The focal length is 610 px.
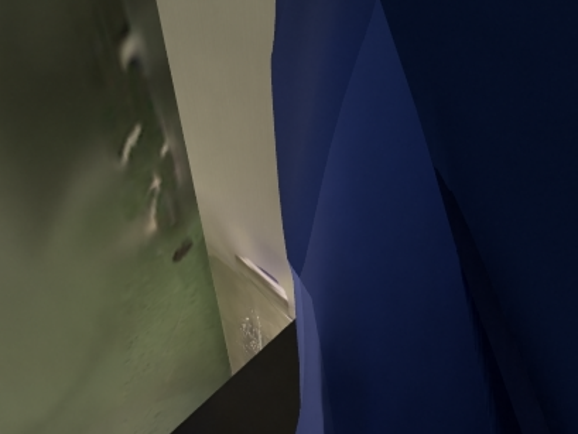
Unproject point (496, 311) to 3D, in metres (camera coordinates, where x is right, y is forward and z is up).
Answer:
(0.018, 0.050, -0.008)

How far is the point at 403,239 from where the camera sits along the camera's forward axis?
0.07 m

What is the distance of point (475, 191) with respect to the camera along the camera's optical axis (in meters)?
0.06

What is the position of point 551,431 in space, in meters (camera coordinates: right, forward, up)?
(0.020, 0.043, -0.016)

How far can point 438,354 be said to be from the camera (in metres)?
0.06

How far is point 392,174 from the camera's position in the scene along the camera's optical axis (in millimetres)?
79

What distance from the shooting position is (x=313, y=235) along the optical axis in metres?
0.12

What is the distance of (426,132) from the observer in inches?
2.63

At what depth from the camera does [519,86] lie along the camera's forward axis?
0.233 feet

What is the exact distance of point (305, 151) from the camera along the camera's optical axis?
12.5cm

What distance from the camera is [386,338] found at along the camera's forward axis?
0.260 ft
